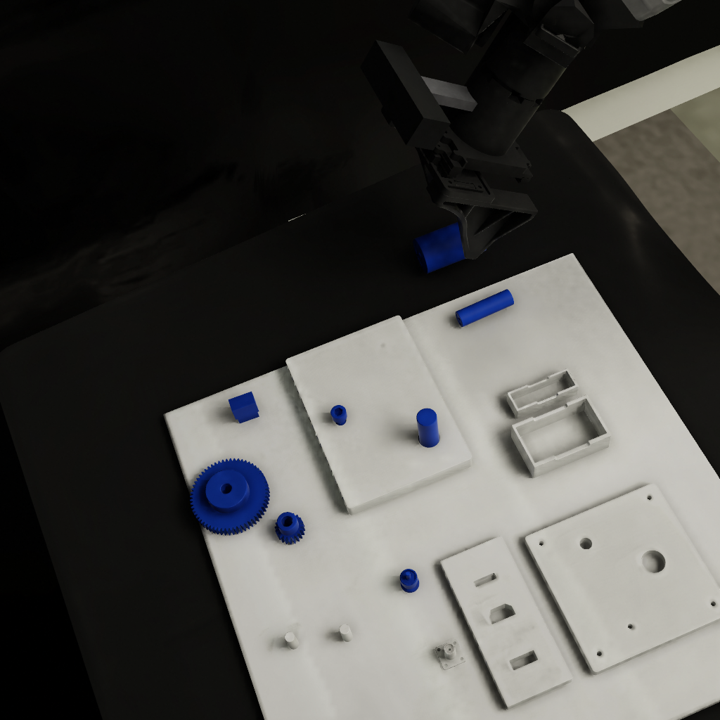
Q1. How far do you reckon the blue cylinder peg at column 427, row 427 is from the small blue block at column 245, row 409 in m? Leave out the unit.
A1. 0.157

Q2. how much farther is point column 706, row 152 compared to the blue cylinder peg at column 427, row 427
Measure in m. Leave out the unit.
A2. 1.383

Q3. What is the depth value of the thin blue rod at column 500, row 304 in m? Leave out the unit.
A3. 0.900

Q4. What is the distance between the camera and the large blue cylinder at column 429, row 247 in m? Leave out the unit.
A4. 0.923

